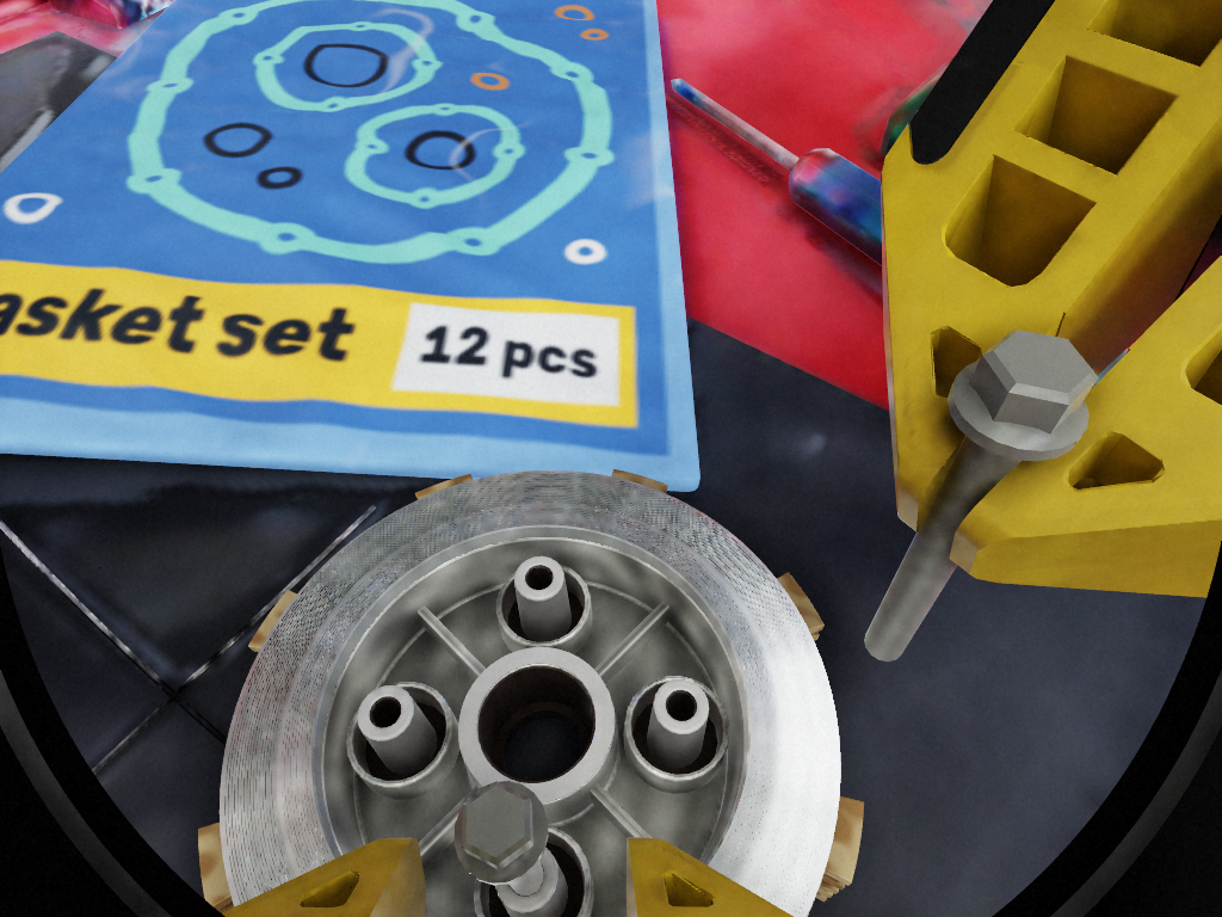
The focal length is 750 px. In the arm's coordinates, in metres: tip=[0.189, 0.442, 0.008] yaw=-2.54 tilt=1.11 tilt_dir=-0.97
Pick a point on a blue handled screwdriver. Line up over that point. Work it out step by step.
Blue handled screwdriver: at (827, 197)
Spot straight below the gripper: (537, 888)
Error right in the image ≈ 0.088 m
Error up in the image ≈ 0.216 m
Image right, in the arm's axes = (cos(yaw), sin(yaw)) = (cos(-2.54), sin(-2.54)) = (-0.824, -0.566)
Image up, in the arm's axes = (-sin(yaw), cos(yaw)) = (0.566, -0.824)
Move = error right · image right + error up · image up = 0.088 · (-0.824, -0.566) + 0.216 · (0.566, -0.824) = (0.050, -0.228) m
Goal = tip + move = (0.189, 0.442) + (0.050, -0.228) = (0.239, 0.214) m
Distance to move = √(0.050² + (-0.228)²) = 0.233 m
Lined up before moving (within 0.02 m)? 0.233 ≥ 0.02, so no
